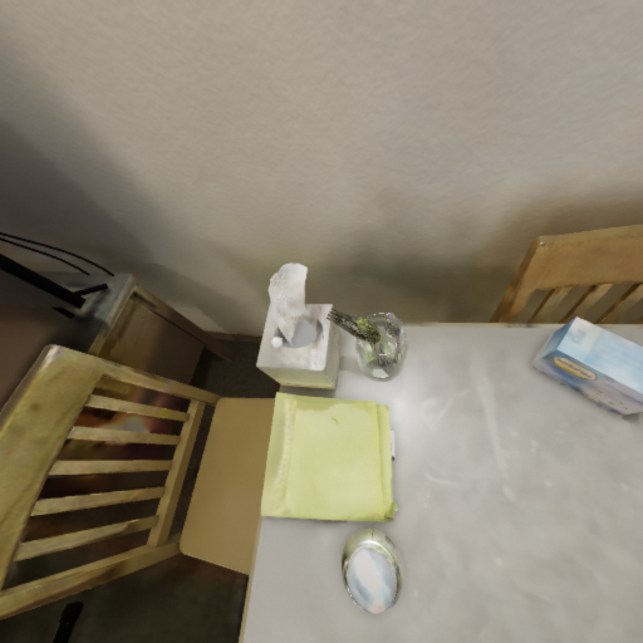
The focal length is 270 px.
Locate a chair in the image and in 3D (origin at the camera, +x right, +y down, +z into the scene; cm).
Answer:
[35,402], at (-51.1, 14.5, 47.7)

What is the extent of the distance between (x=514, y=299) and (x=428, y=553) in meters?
0.435

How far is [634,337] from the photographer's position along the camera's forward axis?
0.448m

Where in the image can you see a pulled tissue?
[290, 295]

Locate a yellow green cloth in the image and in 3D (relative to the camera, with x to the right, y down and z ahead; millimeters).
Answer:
[320, 461], at (-1, 225, 429)

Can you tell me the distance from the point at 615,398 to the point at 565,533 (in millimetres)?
199

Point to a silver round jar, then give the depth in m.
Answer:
[372,570], 0.333 m

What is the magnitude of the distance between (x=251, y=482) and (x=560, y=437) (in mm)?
702

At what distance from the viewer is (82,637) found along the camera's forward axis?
1.022 meters

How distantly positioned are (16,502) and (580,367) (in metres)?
0.922

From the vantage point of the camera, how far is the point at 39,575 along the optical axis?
1.144 metres

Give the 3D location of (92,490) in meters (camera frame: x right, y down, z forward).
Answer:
(-0.650, 0.479, 0.757)

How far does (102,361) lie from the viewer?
1.857ft

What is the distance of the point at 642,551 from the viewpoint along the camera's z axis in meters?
0.339

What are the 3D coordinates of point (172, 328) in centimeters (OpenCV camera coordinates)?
(-57.1, 2.6, 102.2)

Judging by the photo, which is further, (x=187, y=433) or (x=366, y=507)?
(x=187, y=433)

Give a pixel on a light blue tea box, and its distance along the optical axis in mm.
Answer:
(621,381), 356 mm

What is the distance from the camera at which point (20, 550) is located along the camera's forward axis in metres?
0.448

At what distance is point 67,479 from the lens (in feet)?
2.275

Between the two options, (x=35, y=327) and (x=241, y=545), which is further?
(x=35, y=327)

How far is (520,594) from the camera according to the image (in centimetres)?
34.3

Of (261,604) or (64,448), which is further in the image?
(64,448)
